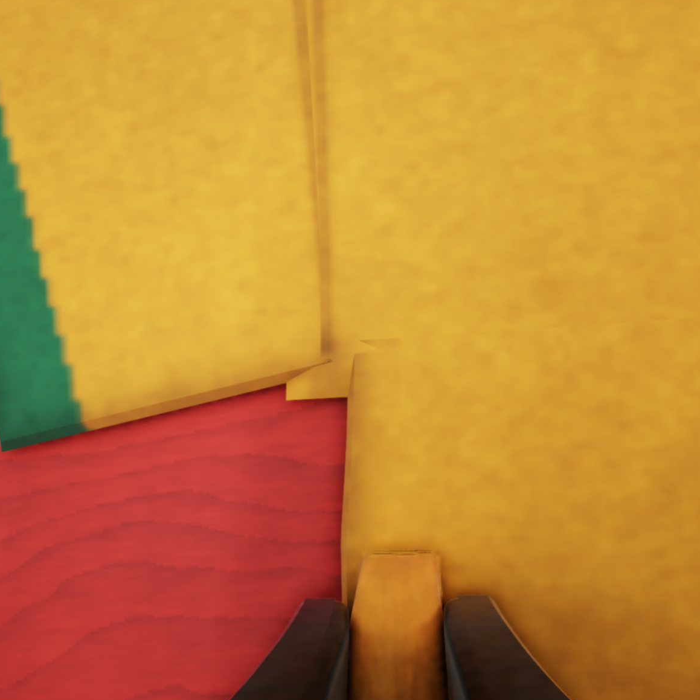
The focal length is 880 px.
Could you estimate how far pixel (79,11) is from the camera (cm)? 14 centimeters
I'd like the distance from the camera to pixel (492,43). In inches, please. 5 inches
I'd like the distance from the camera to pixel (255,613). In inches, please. 5 inches
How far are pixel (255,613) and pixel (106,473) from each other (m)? 0.03 meters
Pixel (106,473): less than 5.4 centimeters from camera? no
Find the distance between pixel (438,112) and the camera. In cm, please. 13 centimeters
